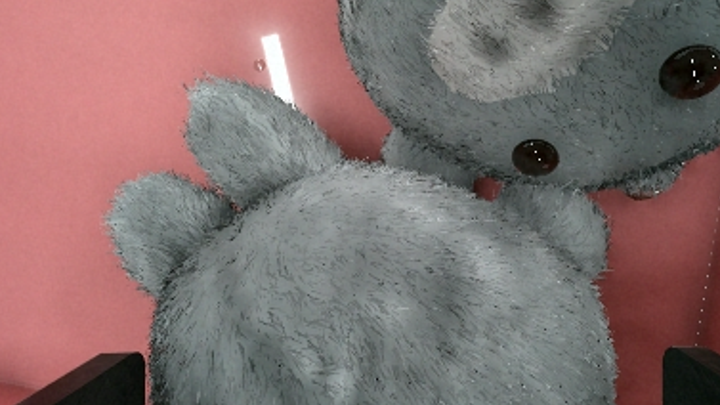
In its own camera frame, must the tool tip rise or drop to point straight at pixel (398,94)? Reply in plain English.
Answer: Shift up, then it points at pixel (398,94).
How far ahead of the fingertips, in the direction they point, is pixel (398,94), in meters? Reply in plain English.
Answer: Pixel (398,94) is 0.007 m ahead.
